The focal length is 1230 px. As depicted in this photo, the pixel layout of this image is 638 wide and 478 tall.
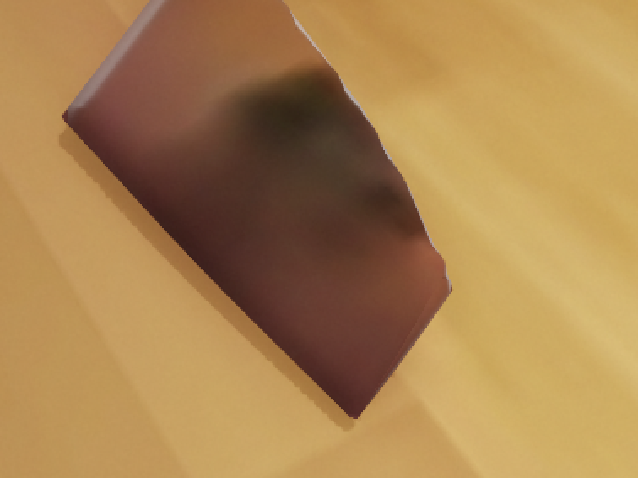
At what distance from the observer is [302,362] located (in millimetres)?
562

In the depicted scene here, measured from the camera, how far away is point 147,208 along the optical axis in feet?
2.042

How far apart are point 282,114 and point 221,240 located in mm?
85

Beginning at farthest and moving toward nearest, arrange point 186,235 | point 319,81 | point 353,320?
point 319,81 → point 186,235 → point 353,320

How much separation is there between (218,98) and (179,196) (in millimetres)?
68

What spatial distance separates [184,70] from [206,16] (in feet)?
0.146

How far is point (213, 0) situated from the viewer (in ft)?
2.316

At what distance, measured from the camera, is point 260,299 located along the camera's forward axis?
579 mm

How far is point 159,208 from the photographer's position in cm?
61.9

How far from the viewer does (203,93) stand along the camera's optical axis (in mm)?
658

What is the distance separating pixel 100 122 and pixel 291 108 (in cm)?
10.2

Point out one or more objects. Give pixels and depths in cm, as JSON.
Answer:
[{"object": "dark reddish-brown slab", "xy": [221, 81], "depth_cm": 66.2}]

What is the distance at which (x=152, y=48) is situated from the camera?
0.686 metres

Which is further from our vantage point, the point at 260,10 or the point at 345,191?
the point at 260,10

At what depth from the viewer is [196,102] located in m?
0.654

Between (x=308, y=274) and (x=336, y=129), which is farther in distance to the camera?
(x=336, y=129)

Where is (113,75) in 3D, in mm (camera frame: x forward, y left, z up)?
(679, 112, 90)

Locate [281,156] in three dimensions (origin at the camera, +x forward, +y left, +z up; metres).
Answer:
(0.625, 0.019, 0.042)
